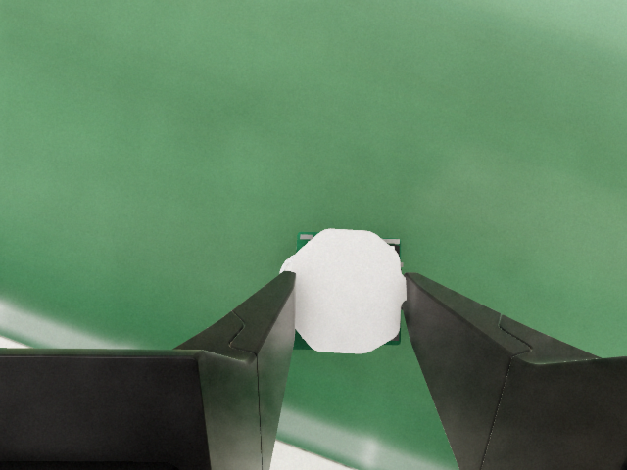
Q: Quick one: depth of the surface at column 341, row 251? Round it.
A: 11 cm
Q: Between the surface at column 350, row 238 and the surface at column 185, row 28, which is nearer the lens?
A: the surface at column 350, row 238
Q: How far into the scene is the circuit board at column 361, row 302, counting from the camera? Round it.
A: 10 cm
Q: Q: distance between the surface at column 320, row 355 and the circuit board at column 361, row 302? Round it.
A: 7 cm
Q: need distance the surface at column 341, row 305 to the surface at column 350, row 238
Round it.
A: 2 cm
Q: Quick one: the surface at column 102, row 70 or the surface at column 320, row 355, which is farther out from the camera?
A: the surface at column 102, row 70
